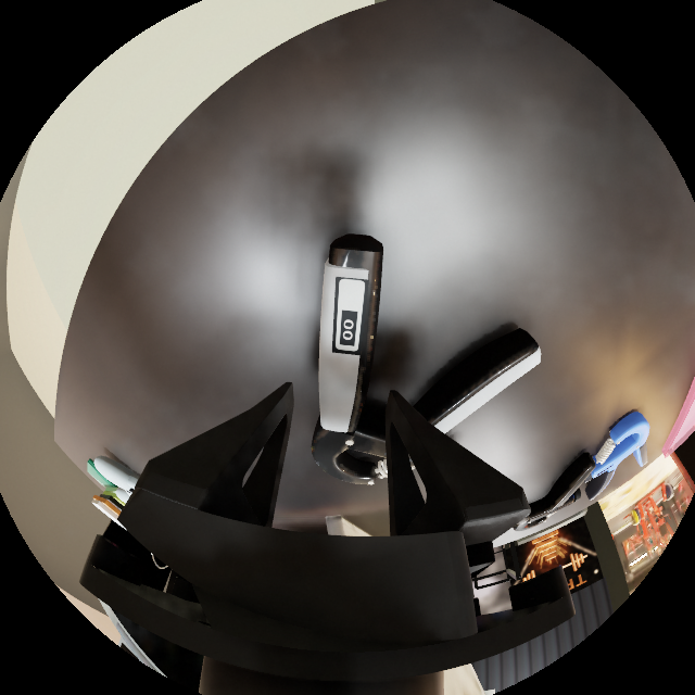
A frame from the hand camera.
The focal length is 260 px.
pixel (538, 200) depth (from camera) ... 3.3 in
pixel (556, 286) distance from pixel (592, 248) ... 1.3 in
pixel (617, 359) observed depth ... 4.5 in
pixel (316, 176) or pixel (361, 528) farther away ... pixel (361, 528)
